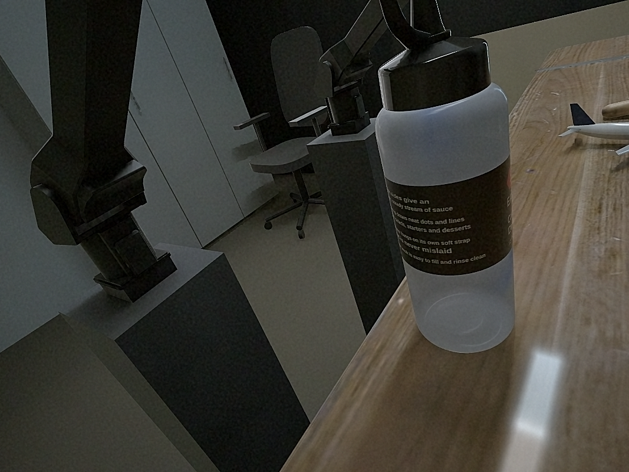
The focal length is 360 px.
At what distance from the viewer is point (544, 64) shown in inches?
29.40

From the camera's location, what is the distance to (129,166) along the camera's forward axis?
0.344 metres

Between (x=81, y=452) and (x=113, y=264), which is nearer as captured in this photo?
(x=113, y=264)

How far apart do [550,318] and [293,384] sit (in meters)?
1.244

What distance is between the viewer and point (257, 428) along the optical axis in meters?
0.496

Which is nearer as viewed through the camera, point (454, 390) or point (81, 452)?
point (454, 390)

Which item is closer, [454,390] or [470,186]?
[470,186]

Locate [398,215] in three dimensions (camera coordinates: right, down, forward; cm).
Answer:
(4.4, -1.1, 18.4)

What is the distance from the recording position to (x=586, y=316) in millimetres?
206

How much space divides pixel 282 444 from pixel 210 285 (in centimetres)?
28.9

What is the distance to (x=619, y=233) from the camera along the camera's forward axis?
255mm

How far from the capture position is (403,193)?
170 millimetres

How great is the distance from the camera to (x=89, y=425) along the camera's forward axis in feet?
4.853

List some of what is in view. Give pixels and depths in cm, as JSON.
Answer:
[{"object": "white bottle", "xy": [451, 176], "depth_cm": 15.3}]

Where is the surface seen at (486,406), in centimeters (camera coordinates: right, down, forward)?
(8.9, 8.8, 18.1)

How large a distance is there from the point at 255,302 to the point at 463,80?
178.6cm

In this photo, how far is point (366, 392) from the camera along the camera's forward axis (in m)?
0.210

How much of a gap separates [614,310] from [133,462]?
151.2 centimetres
